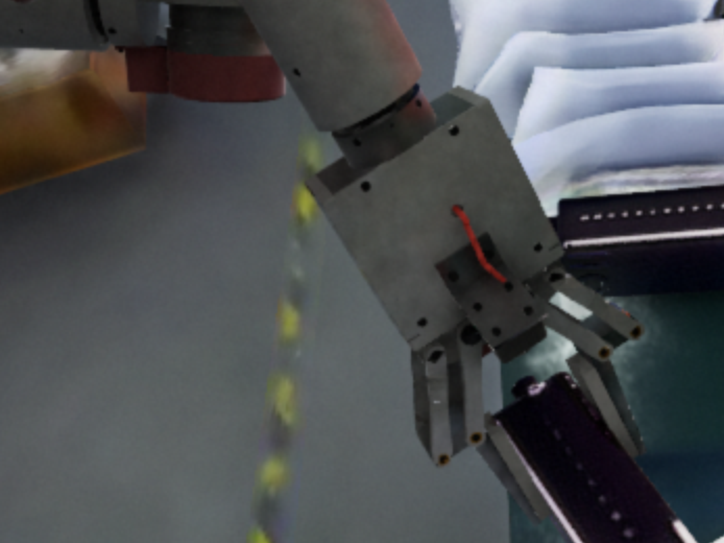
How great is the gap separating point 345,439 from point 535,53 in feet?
3.15

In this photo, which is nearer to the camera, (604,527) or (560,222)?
(604,527)

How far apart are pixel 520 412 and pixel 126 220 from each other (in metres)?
1.76

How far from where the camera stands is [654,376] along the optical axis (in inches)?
26.50

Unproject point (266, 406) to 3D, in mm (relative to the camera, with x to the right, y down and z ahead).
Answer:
(-171, 242, 1712)

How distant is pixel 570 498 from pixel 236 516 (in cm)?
121.6

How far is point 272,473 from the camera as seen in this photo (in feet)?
5.32

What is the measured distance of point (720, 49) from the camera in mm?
774

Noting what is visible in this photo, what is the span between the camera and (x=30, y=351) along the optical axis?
6.453 ft

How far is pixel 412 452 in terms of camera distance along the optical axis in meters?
1.57

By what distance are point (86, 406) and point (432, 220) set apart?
1564mm

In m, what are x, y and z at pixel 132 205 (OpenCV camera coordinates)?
(-0.505, -0.144, 2.152)

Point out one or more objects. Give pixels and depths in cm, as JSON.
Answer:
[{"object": "long dark box", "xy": [595, 516], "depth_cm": 44.7}]

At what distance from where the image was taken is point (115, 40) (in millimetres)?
602

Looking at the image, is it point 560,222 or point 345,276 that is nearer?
point 560,222

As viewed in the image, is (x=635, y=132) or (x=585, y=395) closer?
(x=585, y=395)

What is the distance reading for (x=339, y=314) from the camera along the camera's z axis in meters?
1.79

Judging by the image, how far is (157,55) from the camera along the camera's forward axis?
0.61 meters
